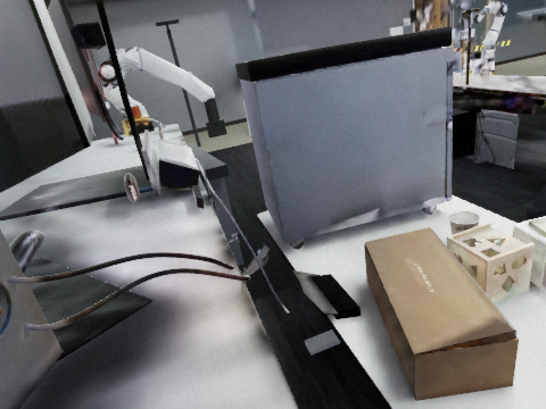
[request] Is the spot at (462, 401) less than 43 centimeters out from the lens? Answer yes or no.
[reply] no
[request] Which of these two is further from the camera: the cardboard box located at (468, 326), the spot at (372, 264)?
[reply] the spot at (372, 264)
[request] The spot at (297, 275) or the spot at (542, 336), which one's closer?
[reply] the spot at (542, 336)
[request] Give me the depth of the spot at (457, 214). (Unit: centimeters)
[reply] about 114.2 centimeters
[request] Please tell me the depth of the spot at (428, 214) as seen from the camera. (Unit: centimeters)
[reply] about 136.6 centimeters
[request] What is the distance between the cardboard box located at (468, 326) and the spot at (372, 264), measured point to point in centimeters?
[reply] about 30.9 centimeters
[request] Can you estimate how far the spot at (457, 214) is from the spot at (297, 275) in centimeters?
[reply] about 54.9 centimeters
